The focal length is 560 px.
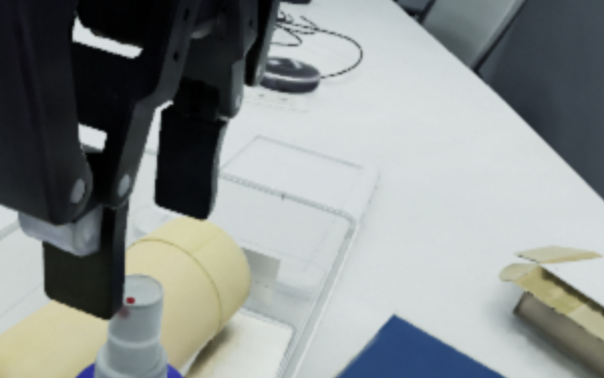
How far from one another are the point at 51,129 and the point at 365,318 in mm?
447

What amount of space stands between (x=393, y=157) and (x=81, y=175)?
77.9 centimetres

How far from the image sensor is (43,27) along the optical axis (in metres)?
0.083

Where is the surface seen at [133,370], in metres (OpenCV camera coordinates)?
(-0.061, 0.066, 0.191)

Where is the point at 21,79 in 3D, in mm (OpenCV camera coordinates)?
(-43, -16, 83)

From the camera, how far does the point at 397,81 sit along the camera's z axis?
49.10 inches

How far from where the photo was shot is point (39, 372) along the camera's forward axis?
0.266 meters

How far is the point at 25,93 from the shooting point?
0.276ft

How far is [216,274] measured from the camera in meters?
0.388

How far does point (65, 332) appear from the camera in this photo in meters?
0.291

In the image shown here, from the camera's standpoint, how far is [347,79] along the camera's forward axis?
46.74 inches

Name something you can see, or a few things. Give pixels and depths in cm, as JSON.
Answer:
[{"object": "brown cardboard box", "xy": [582, 324], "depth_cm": 47.5}, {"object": "chair", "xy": [478, 23], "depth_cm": 184.6}]

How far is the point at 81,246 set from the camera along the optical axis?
0.403 ft

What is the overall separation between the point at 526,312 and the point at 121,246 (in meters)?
0.501
